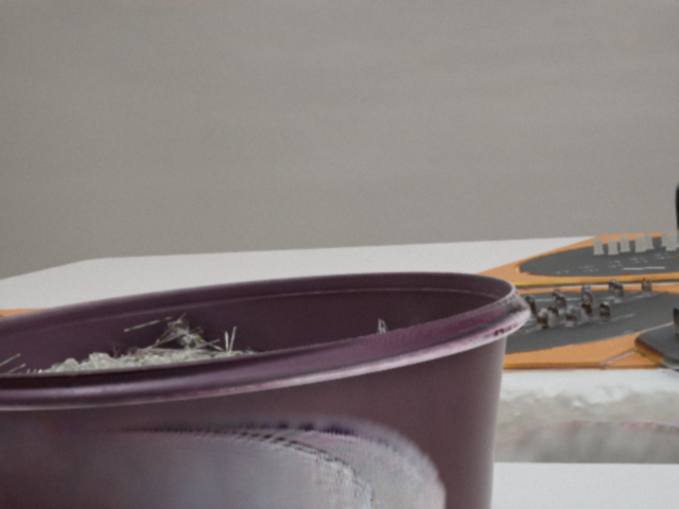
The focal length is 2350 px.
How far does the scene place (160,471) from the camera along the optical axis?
635mm

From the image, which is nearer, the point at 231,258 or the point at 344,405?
the point at 344,405

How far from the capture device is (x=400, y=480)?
65.7 centimetres

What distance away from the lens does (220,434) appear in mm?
632

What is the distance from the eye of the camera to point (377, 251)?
57.47 inches

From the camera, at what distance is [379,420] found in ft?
2.125

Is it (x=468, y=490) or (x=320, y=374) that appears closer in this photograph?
(x=320, y=374)

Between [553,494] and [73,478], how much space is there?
0.686 feet

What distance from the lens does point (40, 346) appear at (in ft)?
2.582

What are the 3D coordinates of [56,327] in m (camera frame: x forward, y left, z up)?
(0.793, 0.095, -0.024)

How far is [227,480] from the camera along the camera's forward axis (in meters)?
0.636

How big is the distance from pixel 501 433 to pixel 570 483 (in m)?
0.098

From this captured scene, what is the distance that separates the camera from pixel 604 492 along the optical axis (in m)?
0.787

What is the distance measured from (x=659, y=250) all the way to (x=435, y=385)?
63.1 cm

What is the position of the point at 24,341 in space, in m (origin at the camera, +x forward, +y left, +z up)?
(0.783, 0.105, -0.029)

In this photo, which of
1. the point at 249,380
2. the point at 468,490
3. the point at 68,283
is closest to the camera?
the point at 249,380

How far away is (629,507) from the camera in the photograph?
29.95 inches

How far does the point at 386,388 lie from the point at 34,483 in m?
0.101

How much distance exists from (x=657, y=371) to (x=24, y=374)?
1.085 feet

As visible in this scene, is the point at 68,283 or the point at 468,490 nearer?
the point at 468,490

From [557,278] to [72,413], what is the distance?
1.923ft

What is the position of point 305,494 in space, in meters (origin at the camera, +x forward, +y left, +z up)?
(0.642, 0.009, -0.066)

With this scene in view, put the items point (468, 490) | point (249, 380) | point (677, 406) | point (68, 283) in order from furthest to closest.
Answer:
point (68, 283)
point (677, 406)
point (468, 490)
point (249, 380)
